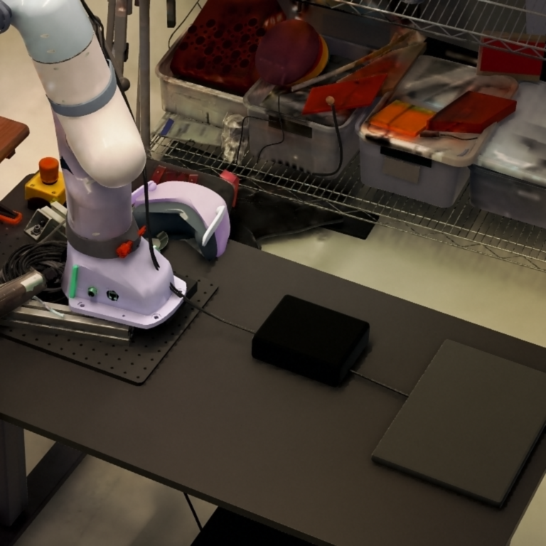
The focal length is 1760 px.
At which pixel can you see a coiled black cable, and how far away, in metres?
(57, 249), 3.245 metres

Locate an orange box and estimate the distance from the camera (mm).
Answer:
(390, 115), 4354 mm

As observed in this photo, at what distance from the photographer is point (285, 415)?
2993 millimetres

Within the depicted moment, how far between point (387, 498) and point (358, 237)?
171.8 cm

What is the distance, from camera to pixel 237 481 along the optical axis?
9.419 feet

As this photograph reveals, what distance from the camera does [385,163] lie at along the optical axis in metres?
4.353

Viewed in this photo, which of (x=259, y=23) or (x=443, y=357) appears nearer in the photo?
(x=443, y=357)

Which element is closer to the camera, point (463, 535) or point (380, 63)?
point (463, 535)

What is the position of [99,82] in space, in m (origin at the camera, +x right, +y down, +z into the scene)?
(-0.278, -0.305, 2.811)

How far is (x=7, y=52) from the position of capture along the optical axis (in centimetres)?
511.2

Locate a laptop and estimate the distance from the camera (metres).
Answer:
[495, 411], 2.992 metres

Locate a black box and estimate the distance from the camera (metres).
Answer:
(320,348), 3.052 metres

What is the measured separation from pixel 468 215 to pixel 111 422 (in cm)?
165.4

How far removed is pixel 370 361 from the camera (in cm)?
310.5

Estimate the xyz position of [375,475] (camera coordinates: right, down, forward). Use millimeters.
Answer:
(168, 332, 2893)

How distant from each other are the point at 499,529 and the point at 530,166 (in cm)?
163.5

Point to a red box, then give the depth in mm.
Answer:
(486,109), 4366 mm

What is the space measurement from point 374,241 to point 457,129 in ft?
1.240

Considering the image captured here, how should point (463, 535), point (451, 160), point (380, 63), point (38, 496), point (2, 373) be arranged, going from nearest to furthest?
1. point (463, 535)
2. point (2, 373)
3. point (38, 496)
4. point (451, 160)
5. point (380, 63)

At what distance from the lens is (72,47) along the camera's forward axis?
108.18 inches

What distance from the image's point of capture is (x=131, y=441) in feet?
9.620

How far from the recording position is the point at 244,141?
4.538 m
